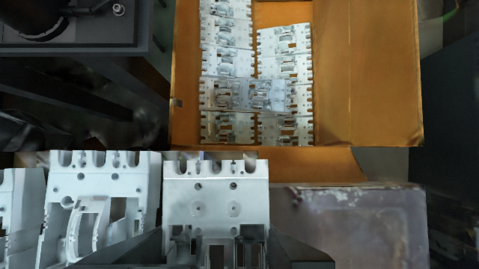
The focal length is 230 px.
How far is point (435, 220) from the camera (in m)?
0.84
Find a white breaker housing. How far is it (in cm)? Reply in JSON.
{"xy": [234, 217], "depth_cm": 16.2}
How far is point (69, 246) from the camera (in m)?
0.16
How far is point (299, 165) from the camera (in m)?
0.36
